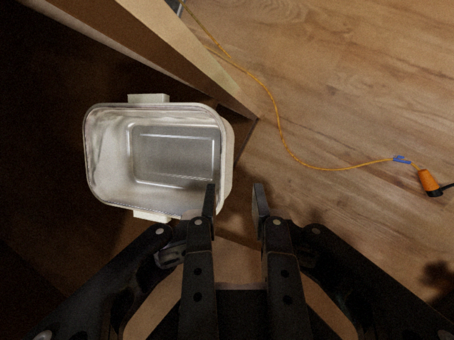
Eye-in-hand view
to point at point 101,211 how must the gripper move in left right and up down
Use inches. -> Left by 9.1 inches, down by 5.4 inches
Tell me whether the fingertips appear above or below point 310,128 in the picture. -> Below
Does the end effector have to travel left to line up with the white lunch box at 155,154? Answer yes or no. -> Yes
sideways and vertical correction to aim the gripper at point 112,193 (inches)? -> Left by 6.4 inches, down by 2.5 inches
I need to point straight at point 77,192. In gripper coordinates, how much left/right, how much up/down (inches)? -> Left by 11.2 inches, down by 4.5 inches
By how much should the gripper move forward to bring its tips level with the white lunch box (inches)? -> Roughly 5.1 inches
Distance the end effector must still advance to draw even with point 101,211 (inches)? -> Roughly 5.4 inches
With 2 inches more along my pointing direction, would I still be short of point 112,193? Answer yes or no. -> Yes
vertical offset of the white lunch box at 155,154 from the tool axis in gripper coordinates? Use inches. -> Down by 0.9 inches
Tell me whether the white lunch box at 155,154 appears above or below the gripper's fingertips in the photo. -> Above
